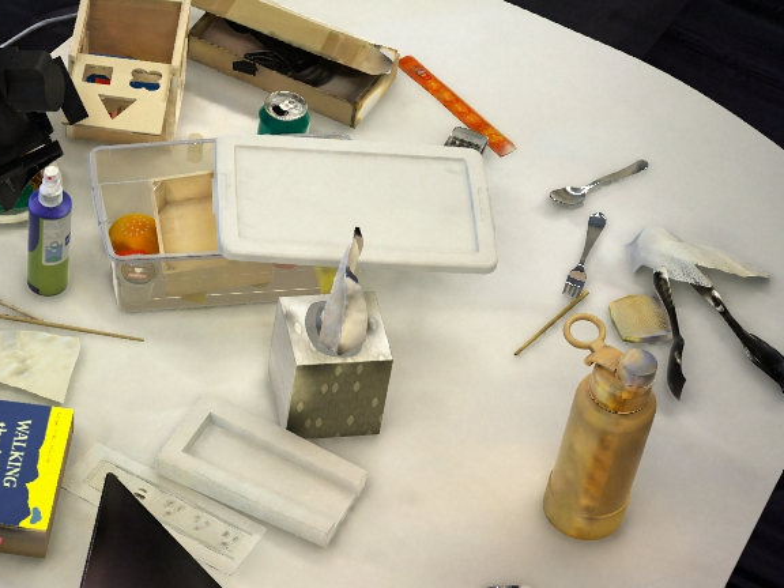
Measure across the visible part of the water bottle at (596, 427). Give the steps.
Actual size ≈ 9.0 cm
Opposite edges: (566, 424), (649, 434)
Apparent size = √((649 − 566)² + (434 − 424)²) = 84 px
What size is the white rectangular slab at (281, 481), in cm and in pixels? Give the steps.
Actual size ≈ 21.7 cm
Opposite edges: (177, 429), (346, 514)
Apparent size = √((346 − 177)² + (514 − 429)²) = 189 px
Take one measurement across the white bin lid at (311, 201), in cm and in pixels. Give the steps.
Actual size ≈ 34.0 cm
Opposite edges: (212, 195), (492, 212)
Apparent size = √((492 − 212)² + (212 − 195)²) = 281 px
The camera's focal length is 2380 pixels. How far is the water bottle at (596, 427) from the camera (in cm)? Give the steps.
Depth = focal length × actual size ÷ apparent size = 2380 × 9.0 ÷ 84 = 255.0 cm
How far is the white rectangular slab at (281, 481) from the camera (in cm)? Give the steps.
Depth = focal length × actual size ÷ apparent size = 2380 × 21.7 ÷ 189 = 273.3 cm
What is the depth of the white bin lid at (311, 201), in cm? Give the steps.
Depth = focal length × actual size ÷ apparent size = 2380 × 34.0 ÷ 281 = 288.0 cm
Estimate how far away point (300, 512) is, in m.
2.633
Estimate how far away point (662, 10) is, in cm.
457.7
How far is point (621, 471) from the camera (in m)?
2.593
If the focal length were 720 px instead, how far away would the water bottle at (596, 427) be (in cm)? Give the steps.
Depth = focal length × actual size ÷ apparent size = 720 × 9.0 ÷ 84 = 77.1 cm
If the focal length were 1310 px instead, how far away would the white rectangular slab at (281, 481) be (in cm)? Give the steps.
Depth = focal length × actual size ÷ apparent size = 1310 × 21.7 ÷ 189 = 150.4 cm
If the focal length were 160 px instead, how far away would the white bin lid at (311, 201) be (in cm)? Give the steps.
Depth = focal length × actual size ÷ apparent size = 160 × 34.0 ÷ 281 = 19.4 cm
